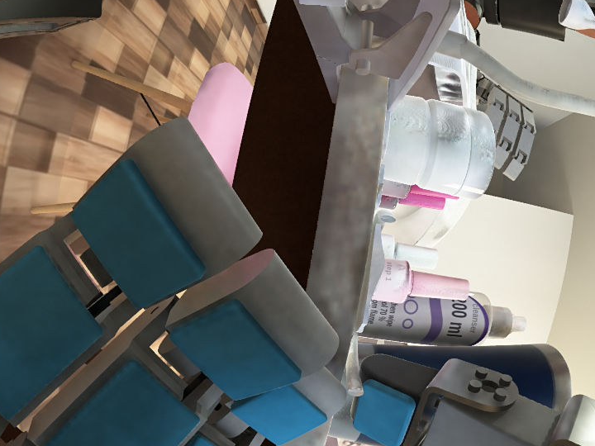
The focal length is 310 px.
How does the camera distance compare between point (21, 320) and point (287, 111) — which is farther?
point (287, 111)

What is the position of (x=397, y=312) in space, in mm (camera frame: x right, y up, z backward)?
(73, -65, -213)

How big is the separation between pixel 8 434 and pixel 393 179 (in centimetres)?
56.5

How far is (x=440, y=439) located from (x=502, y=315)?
0.192m

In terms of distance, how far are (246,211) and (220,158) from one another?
80.6 centimetres

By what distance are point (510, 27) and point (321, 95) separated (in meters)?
0.585

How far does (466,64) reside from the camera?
0.180 meters

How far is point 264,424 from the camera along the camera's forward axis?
74 millimetres

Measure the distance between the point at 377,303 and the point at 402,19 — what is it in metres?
0.183

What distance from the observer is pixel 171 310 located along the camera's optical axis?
66 mm

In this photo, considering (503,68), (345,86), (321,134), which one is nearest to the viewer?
(503,68)

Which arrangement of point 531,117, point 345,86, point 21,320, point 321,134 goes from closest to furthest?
point 21,320, point 345,86, point 321,134, point 531,117

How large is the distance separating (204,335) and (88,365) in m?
0.041

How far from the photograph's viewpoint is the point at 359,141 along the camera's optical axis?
0.102 meters

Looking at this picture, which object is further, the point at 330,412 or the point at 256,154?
the point at 256,154

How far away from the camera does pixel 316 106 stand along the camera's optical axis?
0.201 meters

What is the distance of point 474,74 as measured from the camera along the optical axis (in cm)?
29.7

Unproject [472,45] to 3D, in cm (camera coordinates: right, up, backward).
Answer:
(5.5, 5.5, -7.7)

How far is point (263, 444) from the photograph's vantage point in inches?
7.42

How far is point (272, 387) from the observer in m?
0.058

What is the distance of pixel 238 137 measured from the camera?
865 millimetres

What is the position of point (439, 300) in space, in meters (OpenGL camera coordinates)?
(0.107, -0.058, -0.215)

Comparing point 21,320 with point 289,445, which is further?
point 289,445
